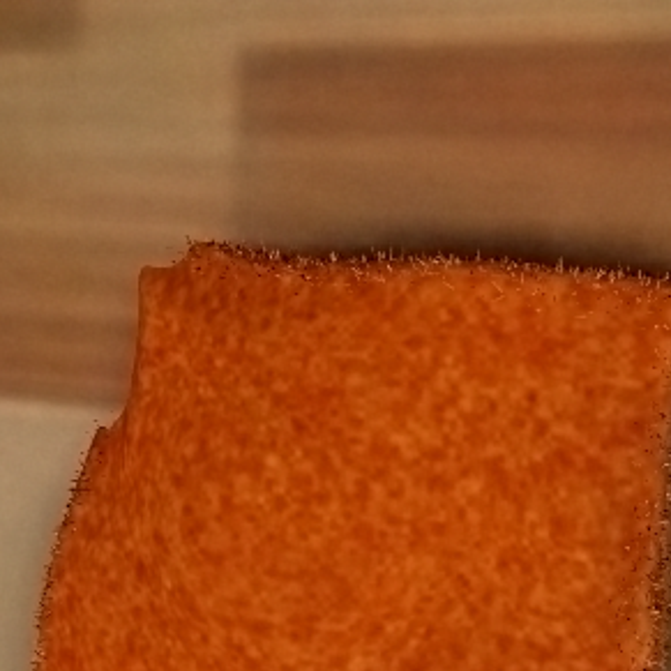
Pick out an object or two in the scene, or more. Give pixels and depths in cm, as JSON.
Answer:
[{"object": "folded orange towel", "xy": [367, 416], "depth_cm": 15.4}]

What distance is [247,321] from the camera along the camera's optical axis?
167 millimetres

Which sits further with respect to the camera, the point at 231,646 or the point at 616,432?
the point at 231,646

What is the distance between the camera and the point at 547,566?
0.14 metres

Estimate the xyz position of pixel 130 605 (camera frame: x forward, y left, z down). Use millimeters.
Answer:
(177, 33, 44)

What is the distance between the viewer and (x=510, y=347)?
0.14 meters

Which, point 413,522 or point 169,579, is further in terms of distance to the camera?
point 169,579

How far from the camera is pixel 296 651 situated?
0.528 feet

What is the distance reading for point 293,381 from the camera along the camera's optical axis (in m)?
0.16

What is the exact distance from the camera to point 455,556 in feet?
0.49

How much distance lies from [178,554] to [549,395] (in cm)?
6.7

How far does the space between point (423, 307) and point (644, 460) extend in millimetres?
37

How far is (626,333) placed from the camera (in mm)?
138

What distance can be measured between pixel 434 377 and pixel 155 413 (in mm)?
52

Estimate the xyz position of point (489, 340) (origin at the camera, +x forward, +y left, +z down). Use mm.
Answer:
(146, -21, 1)

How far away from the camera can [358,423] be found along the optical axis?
0.508 feet

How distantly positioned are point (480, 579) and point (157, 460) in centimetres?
5.8
